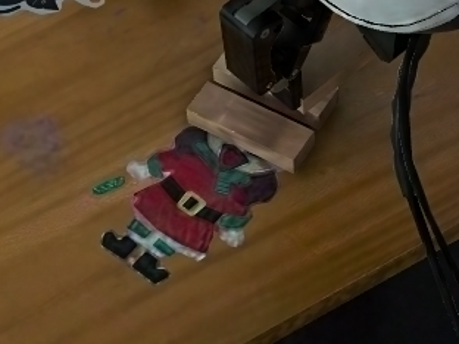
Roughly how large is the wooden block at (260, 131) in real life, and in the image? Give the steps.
Real size ≈ 7.7 cm
Opposite edges: (194, 99), (307, 154)
Size in the image = √((307 - 194)² + (154 - 99)²) = 126 px
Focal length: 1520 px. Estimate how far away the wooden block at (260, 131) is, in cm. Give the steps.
Distance from the camera = focal length · real size / size in the image = 1520 · 7.7 / 126 = 92.9 cm
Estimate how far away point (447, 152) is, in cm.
90.4
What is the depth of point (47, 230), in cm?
90.8
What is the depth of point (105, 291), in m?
0.88
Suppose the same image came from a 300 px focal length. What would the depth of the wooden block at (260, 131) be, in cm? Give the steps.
Distance from the camera = focal length · real size / size in the image = 300 · 7.7 / 126 = 18.3 cm
